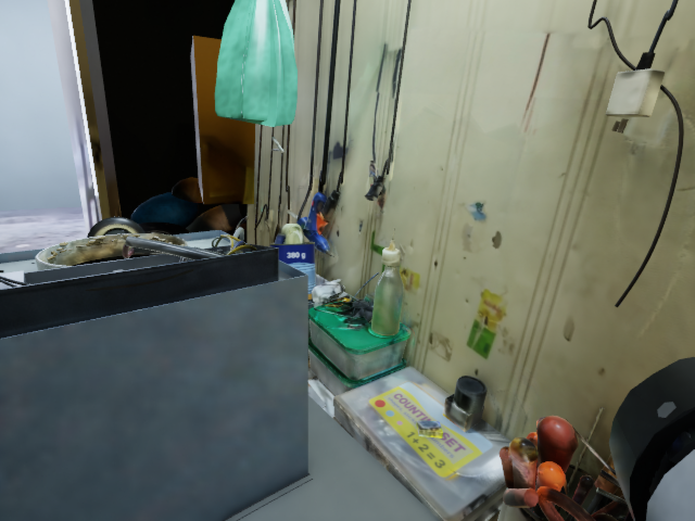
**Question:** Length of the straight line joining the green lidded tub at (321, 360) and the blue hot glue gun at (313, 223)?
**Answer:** approx. 349 millimetres

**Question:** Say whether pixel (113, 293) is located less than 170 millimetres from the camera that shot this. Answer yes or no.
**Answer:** no

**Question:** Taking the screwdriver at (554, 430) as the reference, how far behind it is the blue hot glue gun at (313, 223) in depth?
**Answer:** approx. 560 millimetres

